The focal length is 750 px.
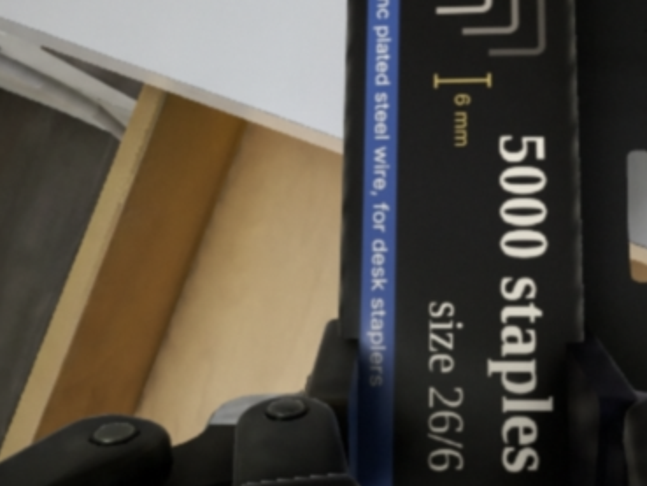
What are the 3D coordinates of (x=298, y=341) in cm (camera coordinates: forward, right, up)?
(39.4, -1.2, -5.2)

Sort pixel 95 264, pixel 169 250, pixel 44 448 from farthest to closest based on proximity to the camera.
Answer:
pixel 169 250 > pixel 95 264 > pixel 44 448

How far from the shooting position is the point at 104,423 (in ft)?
0.294

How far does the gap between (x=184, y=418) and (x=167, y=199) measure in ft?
0.399

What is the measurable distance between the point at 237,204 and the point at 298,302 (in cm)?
6.4

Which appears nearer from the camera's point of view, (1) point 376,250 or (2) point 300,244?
(1) point 376,250

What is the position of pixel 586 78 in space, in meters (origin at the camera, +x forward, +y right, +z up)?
(0.153, 0.055, 0.035)

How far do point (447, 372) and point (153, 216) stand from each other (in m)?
0.265

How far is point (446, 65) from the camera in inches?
5.00

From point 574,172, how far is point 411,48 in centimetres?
3.5

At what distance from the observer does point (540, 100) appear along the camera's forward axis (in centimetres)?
12.3

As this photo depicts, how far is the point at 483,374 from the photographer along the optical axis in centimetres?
11.6

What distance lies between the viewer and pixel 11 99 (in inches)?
51.73

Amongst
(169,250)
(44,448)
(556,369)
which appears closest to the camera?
(44,448)

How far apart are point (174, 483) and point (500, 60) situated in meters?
0.085

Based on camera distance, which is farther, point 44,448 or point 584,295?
point 584,295

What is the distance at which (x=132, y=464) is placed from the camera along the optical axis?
0.081 meters

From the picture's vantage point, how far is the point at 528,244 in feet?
0.389

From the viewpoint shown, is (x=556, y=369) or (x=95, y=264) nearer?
(x=556, y=369)

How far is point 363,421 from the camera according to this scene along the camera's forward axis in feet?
0.387

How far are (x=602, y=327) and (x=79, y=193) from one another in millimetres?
1209

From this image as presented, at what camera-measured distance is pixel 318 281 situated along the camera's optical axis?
394mm

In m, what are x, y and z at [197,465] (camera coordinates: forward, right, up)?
(0.089, -0.015, -0.026)
